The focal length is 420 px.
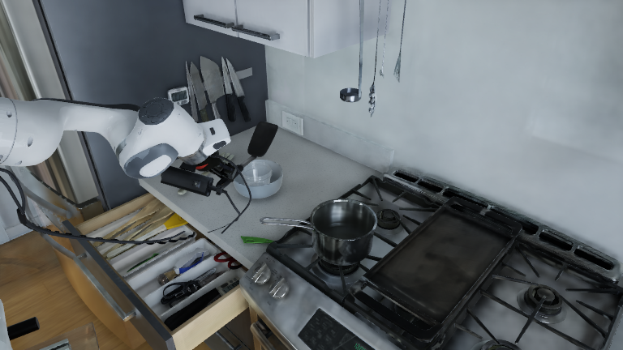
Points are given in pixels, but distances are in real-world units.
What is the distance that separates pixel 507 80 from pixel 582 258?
51.0 centimetres

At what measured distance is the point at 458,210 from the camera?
1.300 m

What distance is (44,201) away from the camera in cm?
157.4

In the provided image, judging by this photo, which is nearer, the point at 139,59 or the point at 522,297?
the point at 522,297

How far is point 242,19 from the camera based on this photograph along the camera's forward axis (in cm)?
125.5

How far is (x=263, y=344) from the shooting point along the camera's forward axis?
1121mm

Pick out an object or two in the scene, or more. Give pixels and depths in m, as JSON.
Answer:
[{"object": "open utensil drawer", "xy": [96, 264], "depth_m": 1.255}, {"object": "dark griddle", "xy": [466, 258], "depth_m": 1.103}, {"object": "black-handled scissors", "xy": [204, 280], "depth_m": 1.303}, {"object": "knife", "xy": [197, 83], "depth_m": 1.581}, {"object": "black spatula", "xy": [266, 132], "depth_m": 1.294}, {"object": "steel saucepan", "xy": [345, 245], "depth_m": 1.050}]

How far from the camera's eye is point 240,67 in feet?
5.618

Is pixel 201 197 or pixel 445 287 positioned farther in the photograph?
pixel 201 197

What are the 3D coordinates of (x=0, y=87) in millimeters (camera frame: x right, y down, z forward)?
(-1032, -289, 1399)

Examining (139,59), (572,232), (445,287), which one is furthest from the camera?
(139,59)

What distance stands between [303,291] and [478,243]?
0.494 metres

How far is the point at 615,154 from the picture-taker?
103.2cm

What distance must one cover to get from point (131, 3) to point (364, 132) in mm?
886

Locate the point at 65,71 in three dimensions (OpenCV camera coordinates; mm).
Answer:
(-728, -306, 1246)

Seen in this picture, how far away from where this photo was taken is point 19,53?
117.3 centimetres

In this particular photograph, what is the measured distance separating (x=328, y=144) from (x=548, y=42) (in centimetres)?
86.7

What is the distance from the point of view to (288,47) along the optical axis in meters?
1.168
